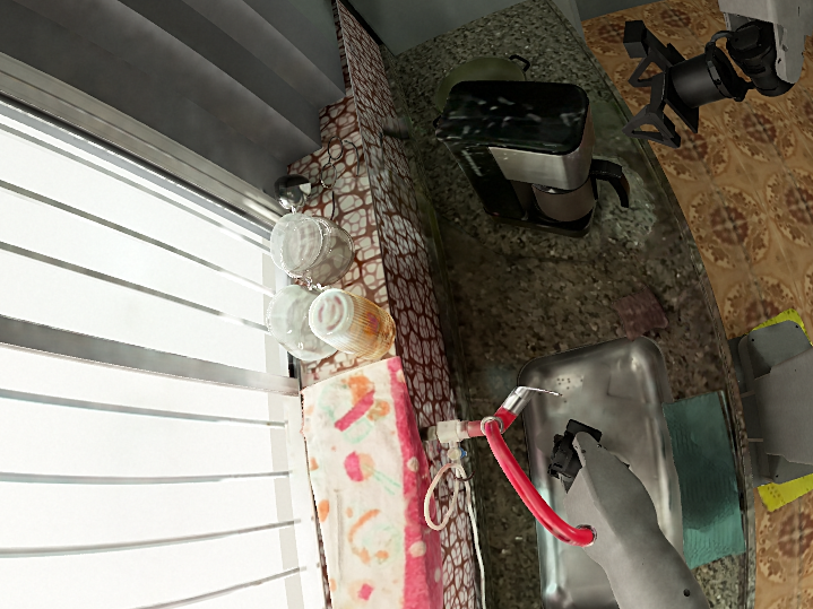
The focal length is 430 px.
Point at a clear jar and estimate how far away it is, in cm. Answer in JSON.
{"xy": [297, 235], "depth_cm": 63.8}
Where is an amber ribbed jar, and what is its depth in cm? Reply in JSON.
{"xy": [353, 329], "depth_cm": 56.4}
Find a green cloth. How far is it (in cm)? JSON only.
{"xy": [711, 455], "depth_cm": 57.6}
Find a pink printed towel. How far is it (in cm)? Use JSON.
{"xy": [374, 424], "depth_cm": 64.3}
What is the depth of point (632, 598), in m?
0.382
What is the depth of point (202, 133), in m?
0.642
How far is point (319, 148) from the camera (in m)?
0.805
